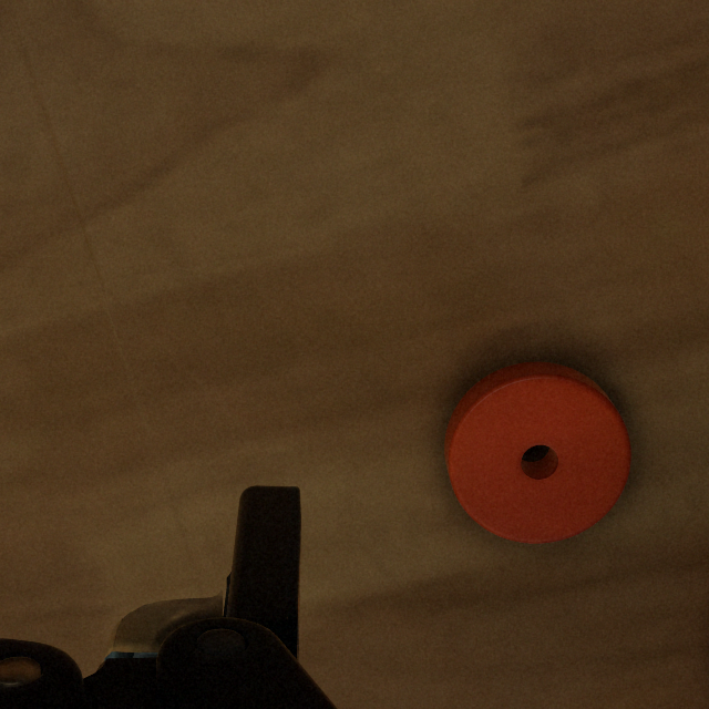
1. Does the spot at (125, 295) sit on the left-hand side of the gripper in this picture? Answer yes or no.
yes
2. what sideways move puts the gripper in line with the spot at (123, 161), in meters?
Roughly 0.062 m left.
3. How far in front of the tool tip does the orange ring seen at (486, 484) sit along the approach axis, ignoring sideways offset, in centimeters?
Approx. 9.2 cm.
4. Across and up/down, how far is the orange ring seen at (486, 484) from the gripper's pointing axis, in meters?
It's 0.012 m right and 0.030 m down.
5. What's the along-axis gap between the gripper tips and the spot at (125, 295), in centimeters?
Approx. 10.4 cm.
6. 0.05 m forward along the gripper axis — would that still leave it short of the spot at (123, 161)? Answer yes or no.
yes
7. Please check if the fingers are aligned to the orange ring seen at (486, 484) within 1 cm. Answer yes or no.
no
